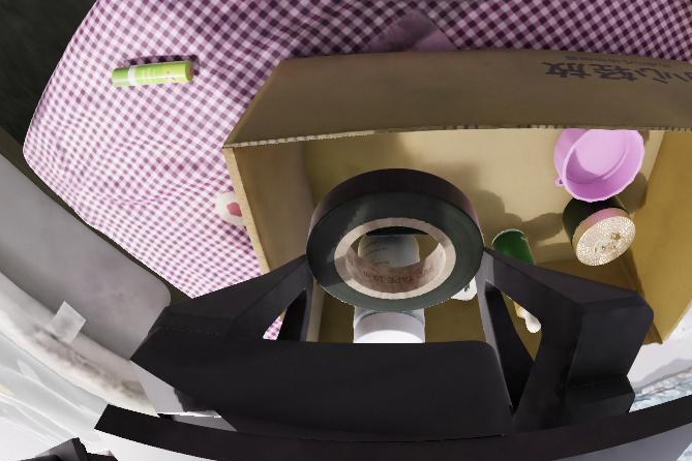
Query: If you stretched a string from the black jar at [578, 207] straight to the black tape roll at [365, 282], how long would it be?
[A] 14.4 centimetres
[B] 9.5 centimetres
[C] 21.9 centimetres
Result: C
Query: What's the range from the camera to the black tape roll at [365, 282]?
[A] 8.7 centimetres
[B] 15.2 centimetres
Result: B
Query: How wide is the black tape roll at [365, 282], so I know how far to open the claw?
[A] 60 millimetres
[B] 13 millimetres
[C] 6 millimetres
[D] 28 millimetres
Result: A
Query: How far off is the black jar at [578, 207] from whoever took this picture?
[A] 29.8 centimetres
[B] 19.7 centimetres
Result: A
